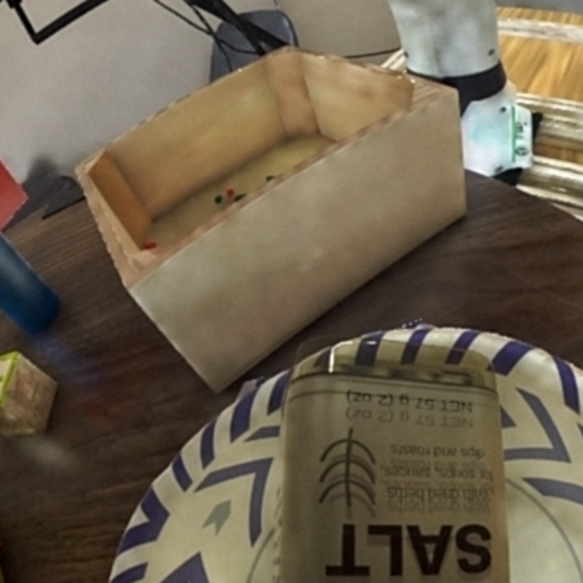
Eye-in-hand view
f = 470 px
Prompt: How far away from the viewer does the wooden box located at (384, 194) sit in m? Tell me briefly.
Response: About 0.168 m from the camera.

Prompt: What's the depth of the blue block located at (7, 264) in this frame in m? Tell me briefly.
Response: 0.224 m.

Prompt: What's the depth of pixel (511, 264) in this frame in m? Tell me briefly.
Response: Close to 0.174 m.

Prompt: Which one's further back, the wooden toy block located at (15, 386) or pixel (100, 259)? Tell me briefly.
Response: Pixel (100, 259) is the farther one.

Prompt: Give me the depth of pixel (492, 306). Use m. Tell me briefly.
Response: Roughly 0.164 m.

